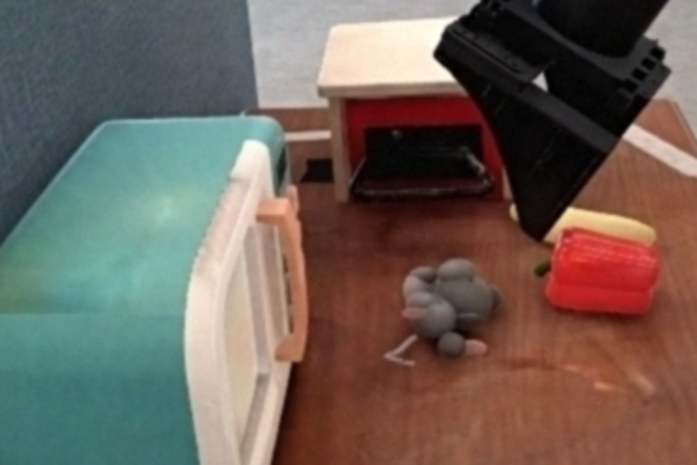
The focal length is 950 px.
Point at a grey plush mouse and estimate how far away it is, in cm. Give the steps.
Pixel: (425, 312)
Edge pixels: (424, 336), (482, 278)
Span in the image = sqrt((482 - 424)^2 + (336 - 278)^2) = 82 px
True span ≈ 5.0 cm
Depth = focal length * true span / span in the image = 950 * 5.0 / 82 = 57.9 cm
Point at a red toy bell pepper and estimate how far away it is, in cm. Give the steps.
Pixel: (621, 271)
Edge pixels: (545, 261), (651, 286)
Span in the image = sqrt((651 - 545)^2 + (286 - 261)^2) = 109 px
True span ≈ 6.2 cm
Depth = focal length * true span / span in the image = 950 * 6.2 / 109 = 54.0 cm
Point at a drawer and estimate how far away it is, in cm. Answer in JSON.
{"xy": [398, 139], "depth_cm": 70.4}
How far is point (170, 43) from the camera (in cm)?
72.7
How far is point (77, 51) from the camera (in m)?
0.55
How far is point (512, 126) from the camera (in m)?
0.50
